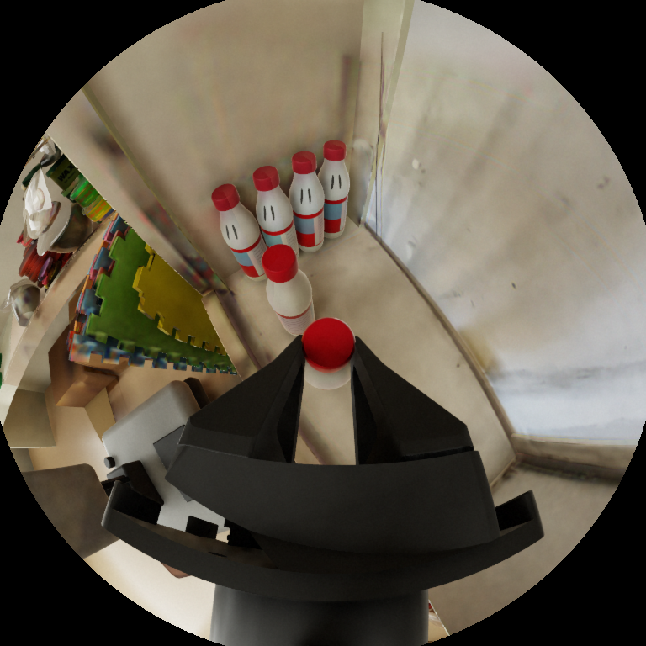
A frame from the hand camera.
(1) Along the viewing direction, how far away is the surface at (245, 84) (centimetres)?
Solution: It's 10.5 centimetres away.
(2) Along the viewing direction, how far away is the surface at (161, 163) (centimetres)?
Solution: It's 12.5 centimetres away.
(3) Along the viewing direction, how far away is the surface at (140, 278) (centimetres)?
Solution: It's 21.1 centimetres away.
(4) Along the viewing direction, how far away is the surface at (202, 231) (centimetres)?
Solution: It's 21.9 centimetres away.
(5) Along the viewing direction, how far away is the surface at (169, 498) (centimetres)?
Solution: It's 44.2 centimetres away.
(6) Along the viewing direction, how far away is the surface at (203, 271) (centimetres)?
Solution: It's 24.2 centimetres away.
